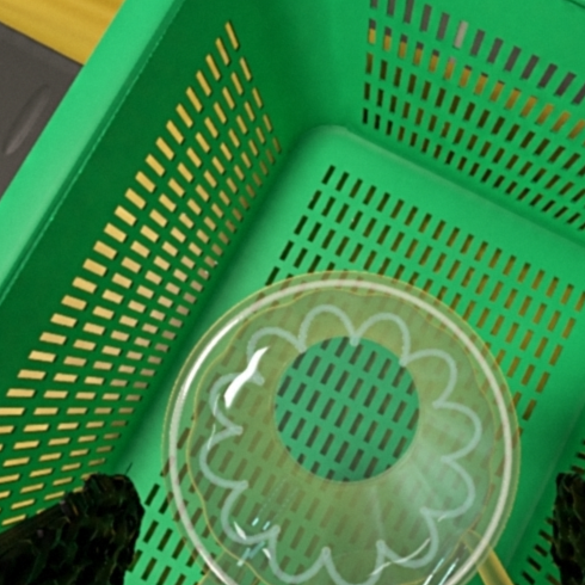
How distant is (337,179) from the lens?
0.237 meters

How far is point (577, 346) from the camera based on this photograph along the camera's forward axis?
0.650 feet

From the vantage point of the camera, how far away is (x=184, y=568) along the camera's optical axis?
0.204 metres

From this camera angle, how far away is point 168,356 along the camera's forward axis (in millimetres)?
222

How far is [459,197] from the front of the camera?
0.737ft

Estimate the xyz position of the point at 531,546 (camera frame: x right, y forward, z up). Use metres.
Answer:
(0.114, 0.173, -0.120)

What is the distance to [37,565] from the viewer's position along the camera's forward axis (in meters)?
0.068

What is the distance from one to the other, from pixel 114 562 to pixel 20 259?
9.8 centimetres

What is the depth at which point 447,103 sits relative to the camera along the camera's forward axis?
193mm

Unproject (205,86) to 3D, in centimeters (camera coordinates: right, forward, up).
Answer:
(-4.2, 26.6, 10.9)

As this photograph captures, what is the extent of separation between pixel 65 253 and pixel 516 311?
197mm

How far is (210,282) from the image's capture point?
22.7 centimetres
